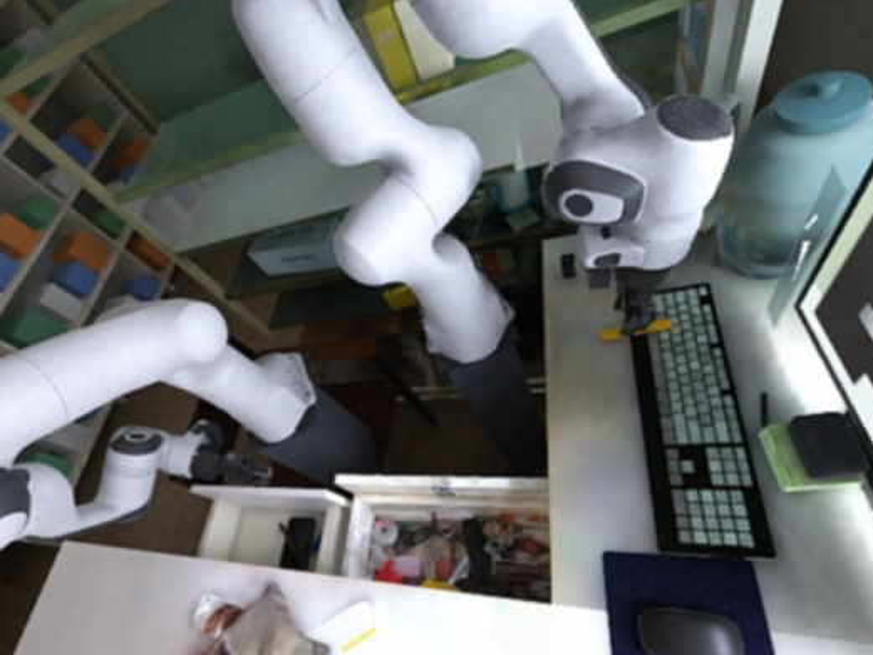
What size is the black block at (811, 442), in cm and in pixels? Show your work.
Actual size ~ 10.0 cm
Edges: (803, 415), (826, 489)
Size in pixels = sqrt((826 - 803)**2 + (489 - 415)**2) = 77 px
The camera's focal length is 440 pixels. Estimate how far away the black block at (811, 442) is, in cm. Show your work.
Distance from the camera = focal length * actual size / size in pixels = 440 * 10.0 / 77 = 57.1 cm
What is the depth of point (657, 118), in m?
0.435
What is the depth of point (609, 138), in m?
0.469
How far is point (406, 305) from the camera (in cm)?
139.2
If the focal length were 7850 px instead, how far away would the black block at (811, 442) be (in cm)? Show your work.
Distance from the camera = focal length * actual size / size in pixels = 7850 * 10.0 / 77 = 1019.5 cm
